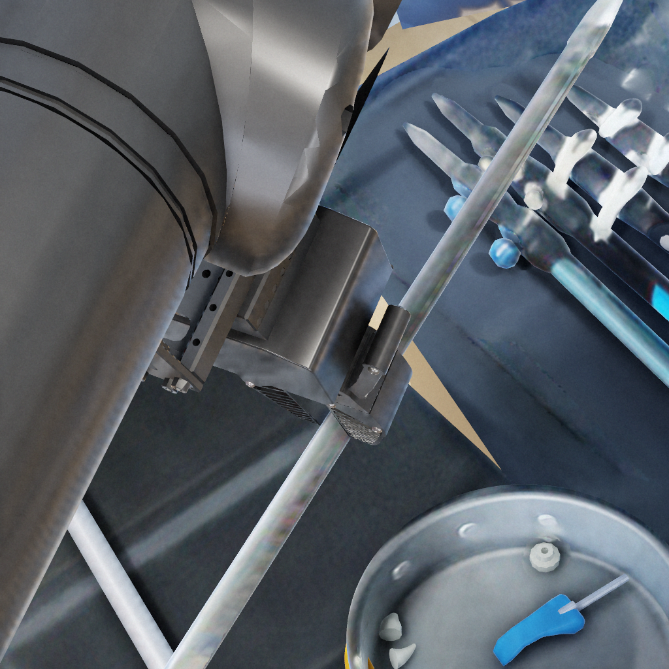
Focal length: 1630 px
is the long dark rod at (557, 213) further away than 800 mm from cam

yes

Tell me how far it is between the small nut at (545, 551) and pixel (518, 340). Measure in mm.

238 mm or so.

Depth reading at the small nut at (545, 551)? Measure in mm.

The small nut at (545, 551) sits about 800 mm away.

